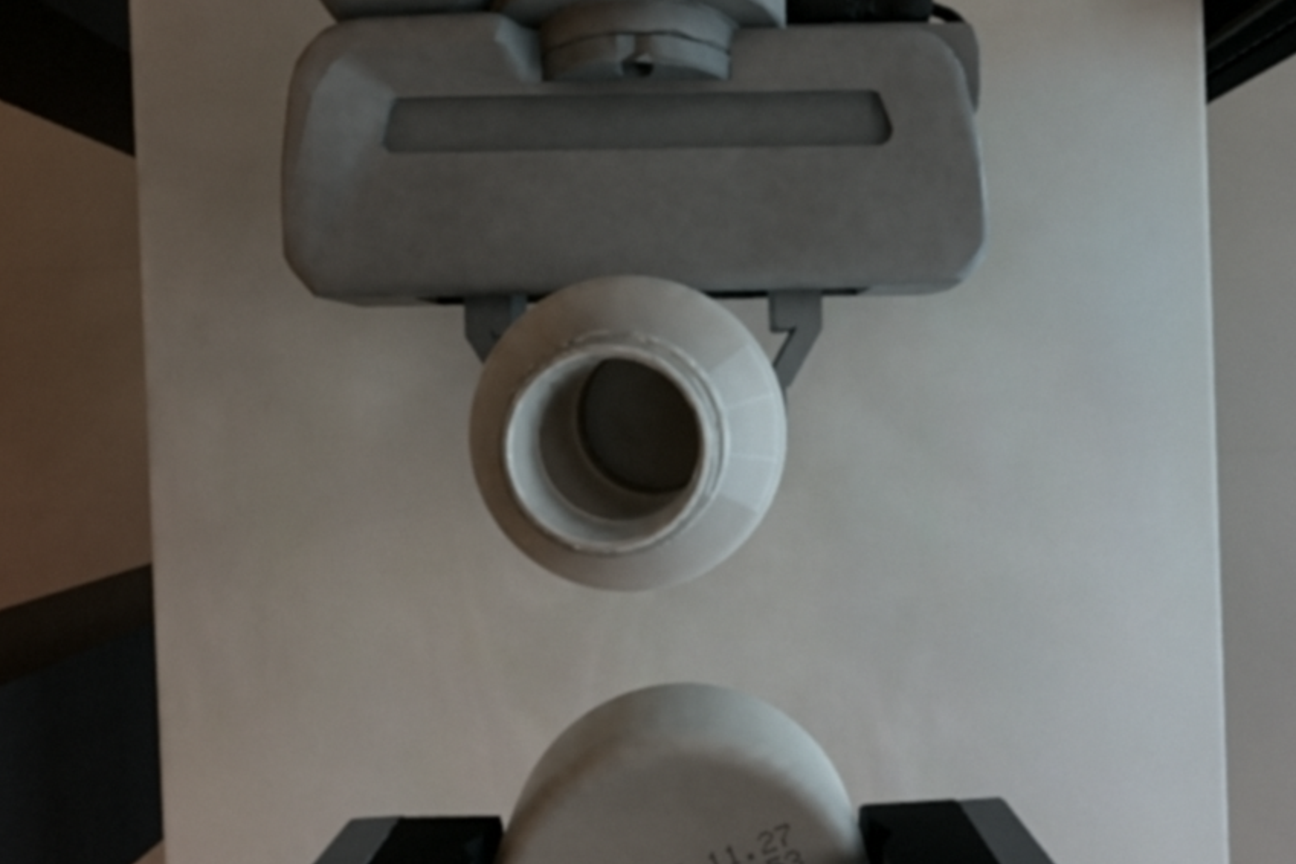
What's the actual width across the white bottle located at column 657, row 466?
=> Width-wise, the white bottle located at column 657, row 466 comes in at 64 millimetres.
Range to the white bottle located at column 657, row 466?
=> The white bottle located at column 657, row 466 appears at a camera distance of 297 millimetres.
